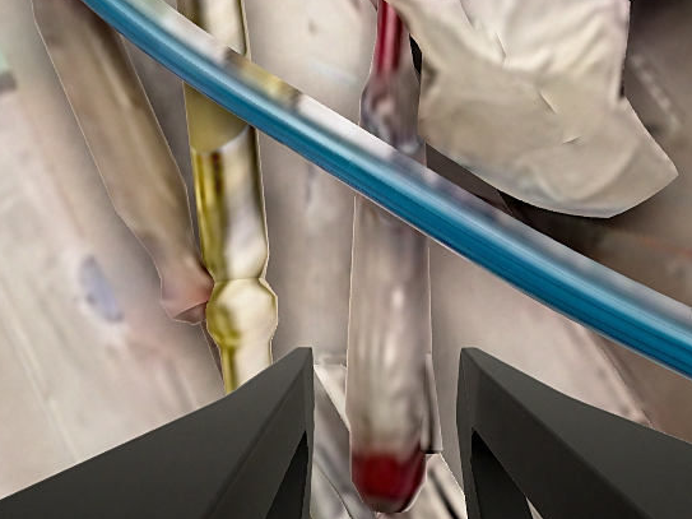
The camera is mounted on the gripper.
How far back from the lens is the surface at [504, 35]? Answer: approx. 12.3 centimeters
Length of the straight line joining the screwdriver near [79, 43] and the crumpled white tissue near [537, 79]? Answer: approx. 9.0 centimeters
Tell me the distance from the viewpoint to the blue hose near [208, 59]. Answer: approx. 12.6 centimeters
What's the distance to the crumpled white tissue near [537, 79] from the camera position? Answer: approx. 12.2 centimeters
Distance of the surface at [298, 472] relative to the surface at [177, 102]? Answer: approx. 8.8 centimeters
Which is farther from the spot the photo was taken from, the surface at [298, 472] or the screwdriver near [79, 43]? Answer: the screwdriver near [79, 43]
